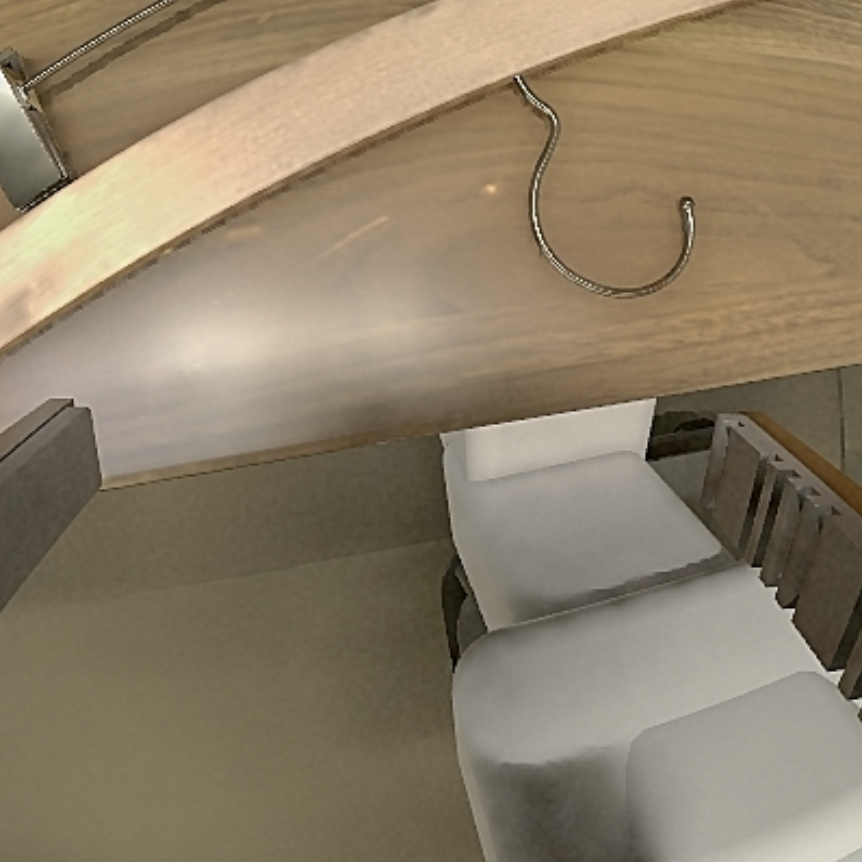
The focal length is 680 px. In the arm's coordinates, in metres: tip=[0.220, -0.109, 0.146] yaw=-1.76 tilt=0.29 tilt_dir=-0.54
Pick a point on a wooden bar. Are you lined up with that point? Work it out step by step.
Wooden bar: at (447, 40)
Spot straight below the gripper: (364, 395)
Offset right in the image ≈ 0.018 m
Offset up in the image ≈ 0.095 m
Image right, in the arm's axes = (cos(yaw), sin(yaw)) = (cos(-1.76), sin(-1.76)) = (-0.188, -0.982)
Image up, in the arm's axes = (-sin(yaw), cos(yaw)) = (0.982, -0.188)
Move = offset right × image right + offset up × image up = 0.018 × (-0.188, -0.982) + 0.095 × (0.982, -0.188) = (0.090, -0.036) m
Goal = tip + move = (0.220, -0.109) + (0.090, -0.036) = (0.310, -0.145) m
Length of the move = √(0.090² + (-0.036)²) = 0.097 m
Lined up (within 0.02 m)? 0.097 ≥ 0.02, so no
